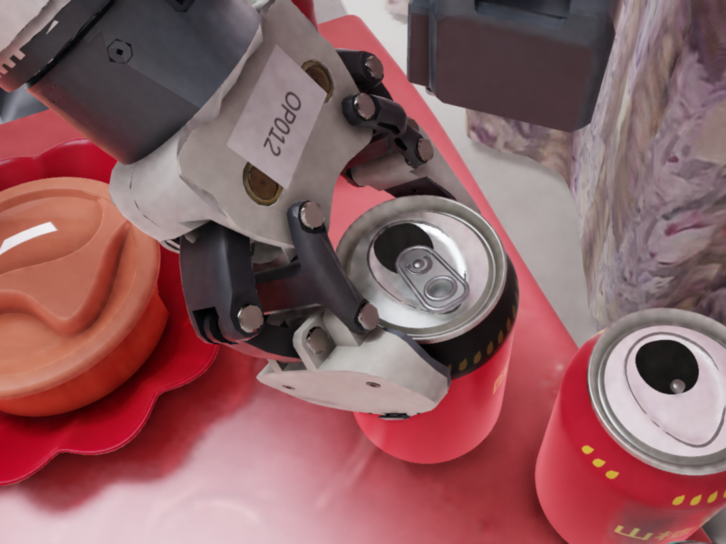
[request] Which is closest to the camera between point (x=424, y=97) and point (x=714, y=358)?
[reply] Point (x=714, y=358).
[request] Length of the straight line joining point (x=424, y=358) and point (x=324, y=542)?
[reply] Approx. 150 mm.
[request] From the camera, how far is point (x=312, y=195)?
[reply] Approx. 207 mm.
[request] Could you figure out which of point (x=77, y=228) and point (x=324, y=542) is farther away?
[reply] Point (x=77, y=228).
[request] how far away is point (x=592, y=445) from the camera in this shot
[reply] Approx. 233 mm.
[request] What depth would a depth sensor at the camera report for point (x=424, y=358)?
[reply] Approx. 212 mm.
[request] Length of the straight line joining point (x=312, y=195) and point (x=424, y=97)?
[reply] Approx. 958 mm.
